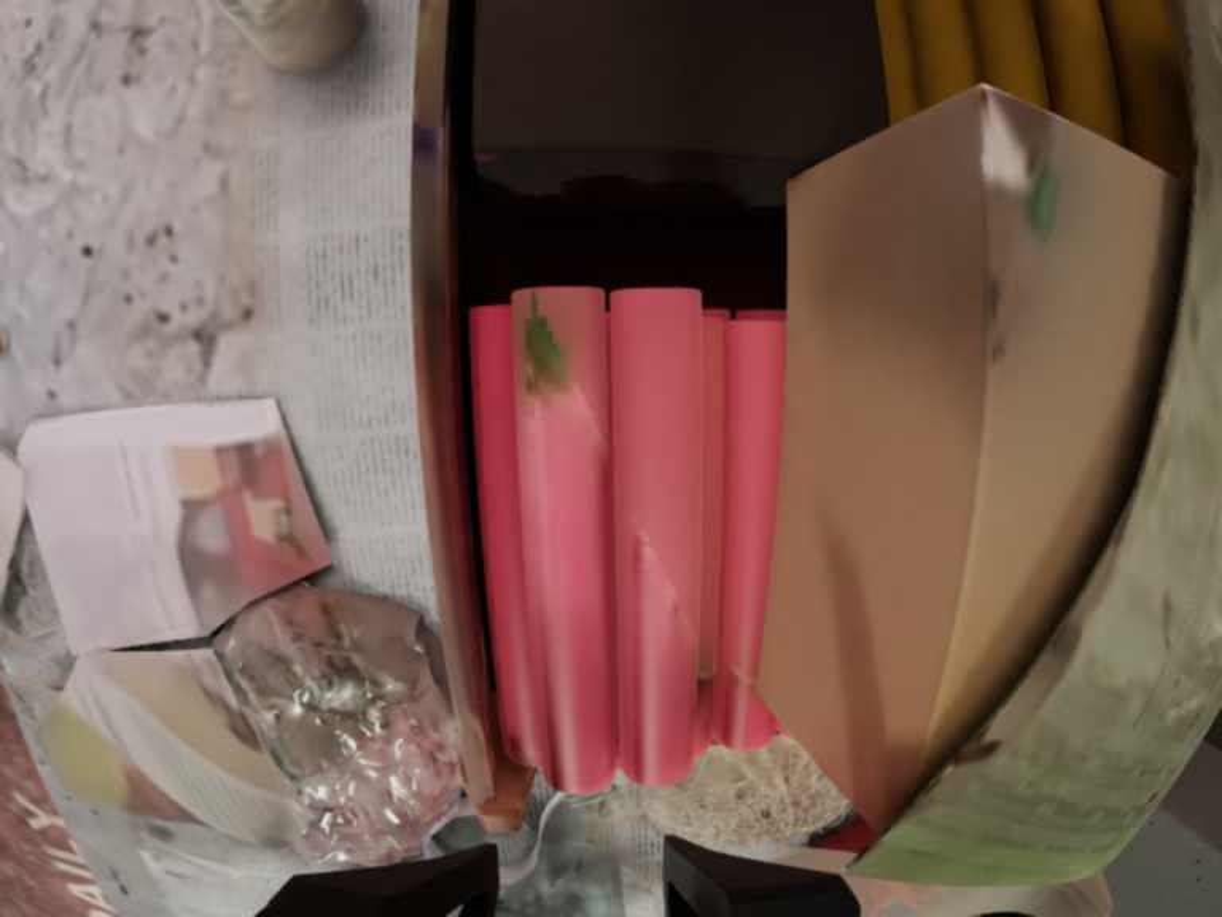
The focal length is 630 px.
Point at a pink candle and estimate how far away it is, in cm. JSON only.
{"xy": [579, 464], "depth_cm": 22.6}
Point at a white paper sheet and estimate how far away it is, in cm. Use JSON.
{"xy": [166, 542], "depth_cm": 31.7}
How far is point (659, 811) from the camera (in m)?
0.387
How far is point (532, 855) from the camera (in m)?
0.398
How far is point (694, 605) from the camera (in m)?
0.248
